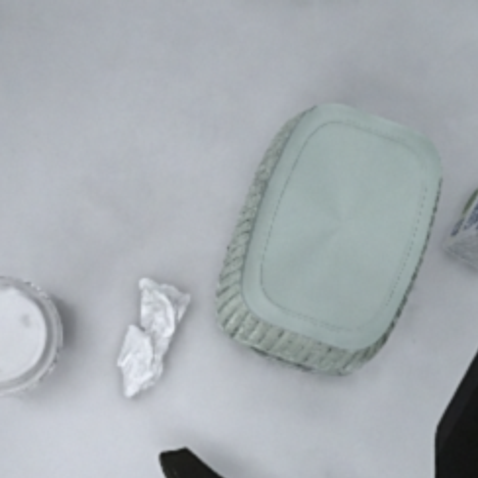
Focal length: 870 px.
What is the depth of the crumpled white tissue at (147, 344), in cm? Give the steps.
True size ~ 10.0 cm
Edge pixels: (132, 395), (166, 285)
Size in the image = sqrt((166 - 132)**2 + (395 - 285)**2) = 115 px
Depth = focal length * true size / size in the image = 870 * 10.0 / 115 = 75.7 cm
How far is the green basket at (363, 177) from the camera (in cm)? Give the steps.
True size ~ 21.4 cm
Edge pixels: (284, 365), (374, 115)
Size in the image = sqrt((374 - 284)**2 + (365 - 115)**2) = 266 px
Depth = focal length * true size / size in the image = 870 * 21.4 / 266 = 70.0 cm
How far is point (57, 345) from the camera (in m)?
0.650
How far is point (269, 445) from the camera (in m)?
0.763
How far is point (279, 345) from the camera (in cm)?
70.8
